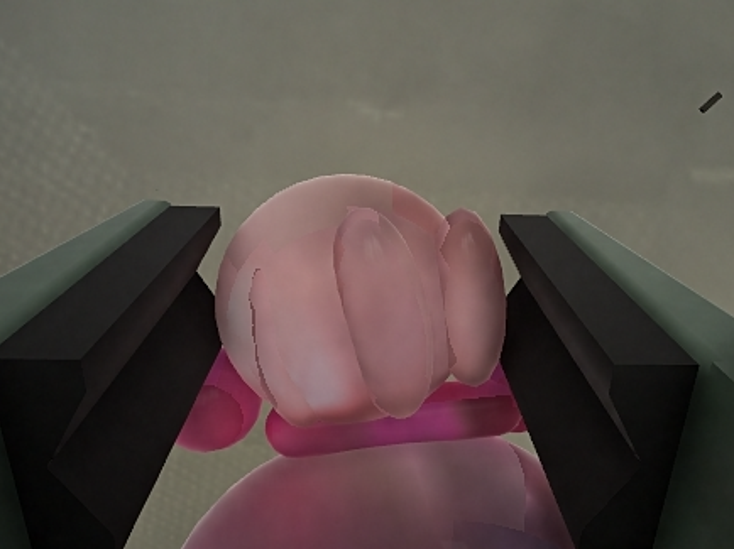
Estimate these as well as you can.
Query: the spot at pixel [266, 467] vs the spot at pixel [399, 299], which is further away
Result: Probably the spot at pixel [266, 467].
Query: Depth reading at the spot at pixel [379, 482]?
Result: It's about 3.6 inches away.
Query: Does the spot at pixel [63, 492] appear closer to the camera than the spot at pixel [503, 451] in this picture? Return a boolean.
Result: true
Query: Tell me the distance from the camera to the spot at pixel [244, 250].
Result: Roughly 3.5 inches from the viewpoint.
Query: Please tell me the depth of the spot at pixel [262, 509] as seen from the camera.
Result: The depth is 3.7 inches.
